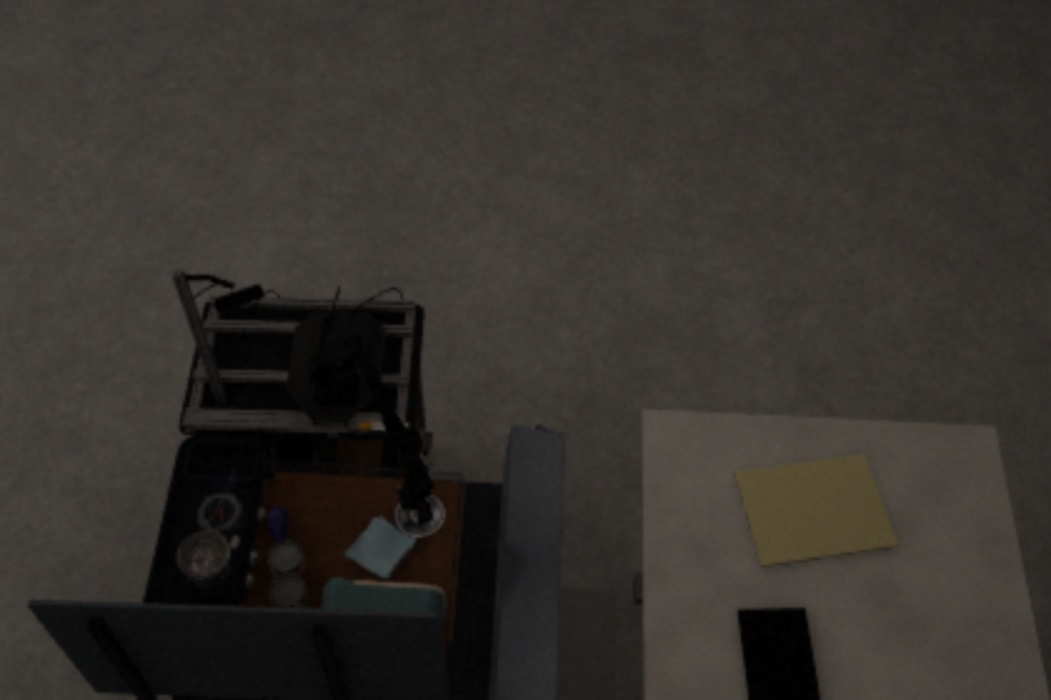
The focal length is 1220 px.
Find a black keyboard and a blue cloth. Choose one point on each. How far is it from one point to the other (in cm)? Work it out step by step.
Black keyboard: pixel (786, 663), depth ≈ 224.8 cm
Blue cloth: pixel (376, 543), depth ≈ 239.9 cm
Gap in the image plane ≈ 80.1 cm
Depth gap = 239.9 - 224.8 = 15.1 cm
Distance = √(gap in the image plane² + depth gap²) = √(80.1² + 15.1²) = 81.5 cm
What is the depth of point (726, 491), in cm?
247.2
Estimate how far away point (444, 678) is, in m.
2.24
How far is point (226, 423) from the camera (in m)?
2.56
